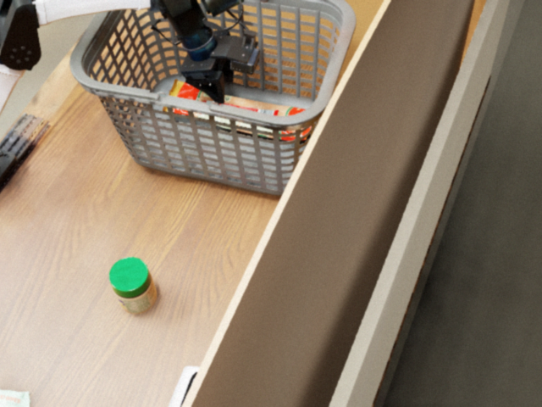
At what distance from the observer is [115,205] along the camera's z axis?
1.434 m

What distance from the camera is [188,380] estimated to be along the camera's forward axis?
116.8 centimetres

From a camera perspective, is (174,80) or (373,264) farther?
(174,80)

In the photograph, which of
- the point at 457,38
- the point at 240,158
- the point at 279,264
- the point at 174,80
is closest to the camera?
the point at 279,264

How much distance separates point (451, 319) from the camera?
2.076 metres

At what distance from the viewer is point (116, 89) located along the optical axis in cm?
121.9

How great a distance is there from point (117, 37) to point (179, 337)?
538mm

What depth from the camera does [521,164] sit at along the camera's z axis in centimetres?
235.4

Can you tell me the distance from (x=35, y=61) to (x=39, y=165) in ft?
1.128

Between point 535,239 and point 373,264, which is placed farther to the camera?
point 535,239

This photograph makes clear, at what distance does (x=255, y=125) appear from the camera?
1.217m

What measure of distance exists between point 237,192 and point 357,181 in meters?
0.729

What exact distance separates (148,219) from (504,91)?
1.538m

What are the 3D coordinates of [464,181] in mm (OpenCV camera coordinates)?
(583, -65, 2329)

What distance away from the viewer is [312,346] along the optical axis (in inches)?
30.72

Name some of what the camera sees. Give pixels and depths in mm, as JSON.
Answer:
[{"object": "grey plastic basket", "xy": [163, 135], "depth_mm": 1320}, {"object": "jar", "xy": [150, 293], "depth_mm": 1275}]

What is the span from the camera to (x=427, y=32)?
0.801m

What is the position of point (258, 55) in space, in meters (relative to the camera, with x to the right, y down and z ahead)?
(-0.021, -0.254, 1.323)
